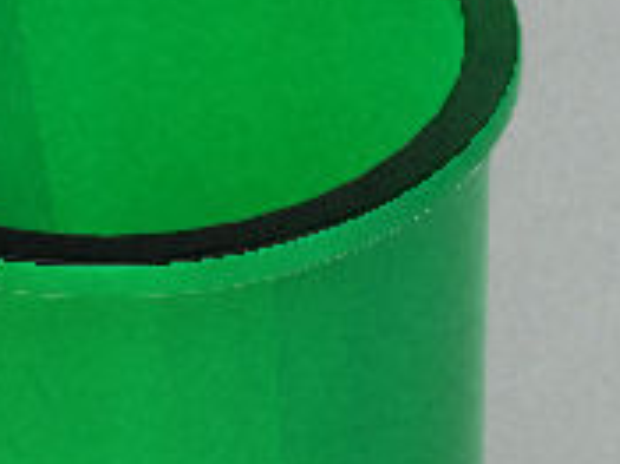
Please compare the point at (253, 352) and the point at (536, 338) and say which is nearer to the camera.
Answer:
The point at (253, 352).
distance camera the point at (589, 249)
Measure in centimeters. Round it.
Answer:
57 cm.
Measure the straight-line distance from the point at (274, 122) to the point at (387, 228). Measure in centimeters. Round it.
Answer:
5 cm.
depth of the point at (253, 143)
Measure in centimeters. Round it.
Answer:
50 cm.
Tell me if the point at (387, 228) is farther away than the point at (604, 47). (Y/N)
Answer:
N.
